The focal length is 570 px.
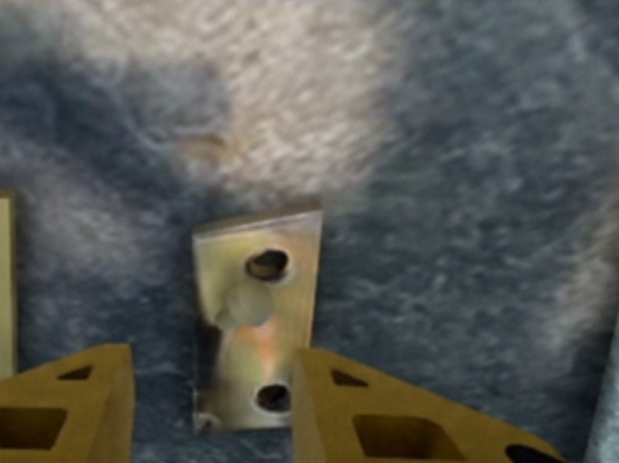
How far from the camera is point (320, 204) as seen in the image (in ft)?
0.383

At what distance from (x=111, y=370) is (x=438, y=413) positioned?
0.043 meters

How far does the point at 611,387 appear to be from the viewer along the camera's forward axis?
0.147 metres

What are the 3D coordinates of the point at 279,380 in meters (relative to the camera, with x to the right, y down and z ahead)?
(-0.009, 0.036, 0.141)

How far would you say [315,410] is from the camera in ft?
0.240

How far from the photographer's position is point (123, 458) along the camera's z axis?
0.278ft

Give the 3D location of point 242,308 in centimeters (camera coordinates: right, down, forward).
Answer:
(-1.4, 1.5, 11.4)

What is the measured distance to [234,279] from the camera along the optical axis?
12.2cm

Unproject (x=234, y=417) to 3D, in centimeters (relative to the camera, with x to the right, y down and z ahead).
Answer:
(-2.1, 4.7, 14.7)

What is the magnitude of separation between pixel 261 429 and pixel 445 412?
0.278 feet

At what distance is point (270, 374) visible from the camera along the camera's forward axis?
0.139 m

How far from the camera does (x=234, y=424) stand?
148 millimetres

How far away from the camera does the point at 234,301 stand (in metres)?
0.115

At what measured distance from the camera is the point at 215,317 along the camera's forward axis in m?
0.124
